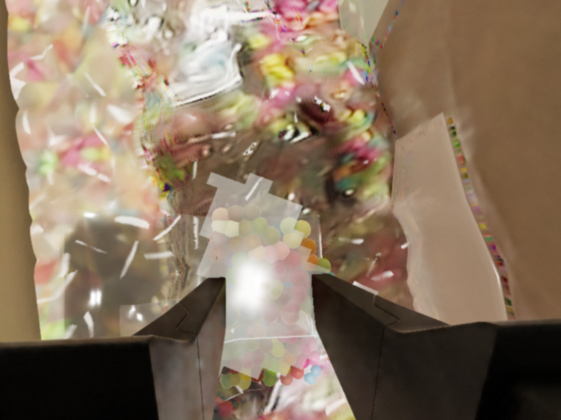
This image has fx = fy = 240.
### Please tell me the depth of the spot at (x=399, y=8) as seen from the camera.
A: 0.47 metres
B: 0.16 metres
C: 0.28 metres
B

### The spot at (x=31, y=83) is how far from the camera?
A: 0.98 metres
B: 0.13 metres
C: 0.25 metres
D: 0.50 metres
B

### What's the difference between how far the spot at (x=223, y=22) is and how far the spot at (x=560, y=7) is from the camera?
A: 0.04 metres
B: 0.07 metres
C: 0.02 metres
A

